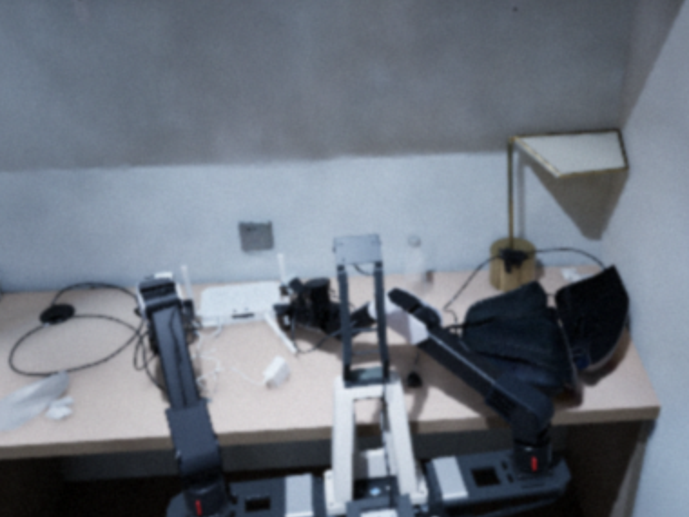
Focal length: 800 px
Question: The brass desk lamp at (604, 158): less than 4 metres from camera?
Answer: yes

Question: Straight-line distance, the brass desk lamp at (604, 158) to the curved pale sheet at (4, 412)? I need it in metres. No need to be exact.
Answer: 1.5 metres

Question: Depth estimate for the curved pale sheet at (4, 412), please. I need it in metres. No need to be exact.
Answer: 1.8 metres

